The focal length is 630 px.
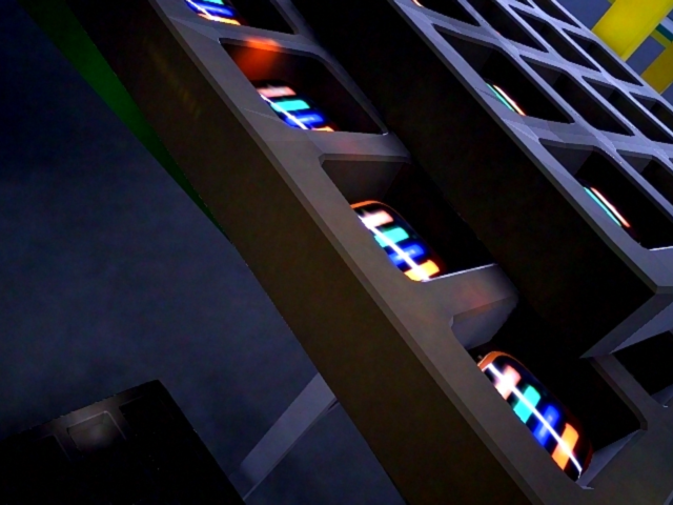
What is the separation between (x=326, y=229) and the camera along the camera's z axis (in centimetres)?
19.7

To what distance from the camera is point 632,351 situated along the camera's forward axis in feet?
0.957

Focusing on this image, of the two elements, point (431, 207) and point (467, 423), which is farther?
point (431, 207)

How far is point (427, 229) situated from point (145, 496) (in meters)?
0.769

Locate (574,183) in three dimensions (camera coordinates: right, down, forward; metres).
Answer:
(0.088, -0.025, 0.228)

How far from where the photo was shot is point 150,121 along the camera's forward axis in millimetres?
251

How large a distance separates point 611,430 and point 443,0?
0.793 feet

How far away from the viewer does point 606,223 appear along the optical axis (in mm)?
216

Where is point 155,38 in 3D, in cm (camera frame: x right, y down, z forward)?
(-6.9, -8.1, 24.2)

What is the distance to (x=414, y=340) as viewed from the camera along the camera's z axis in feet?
0.592

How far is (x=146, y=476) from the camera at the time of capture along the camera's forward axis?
2.890ft

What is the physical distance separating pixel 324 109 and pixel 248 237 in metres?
0.098

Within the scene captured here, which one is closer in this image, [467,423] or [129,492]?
[467,423]

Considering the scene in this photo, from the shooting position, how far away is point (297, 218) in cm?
20.4

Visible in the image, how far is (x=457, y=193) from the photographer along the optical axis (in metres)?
0.249

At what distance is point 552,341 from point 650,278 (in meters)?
0.048

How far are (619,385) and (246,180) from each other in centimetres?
15.3

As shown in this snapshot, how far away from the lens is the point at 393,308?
185mm

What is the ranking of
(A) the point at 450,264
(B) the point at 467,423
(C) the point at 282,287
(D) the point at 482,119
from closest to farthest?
(B) the point at 467,423 → (C) the point at 282,287 → (D) the point at 482,119 → (A) the point at 450,264

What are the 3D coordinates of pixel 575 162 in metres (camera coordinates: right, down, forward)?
(0.109, -0.041, 0.283)

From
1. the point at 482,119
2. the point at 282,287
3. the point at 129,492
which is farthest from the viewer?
the point at 129,492
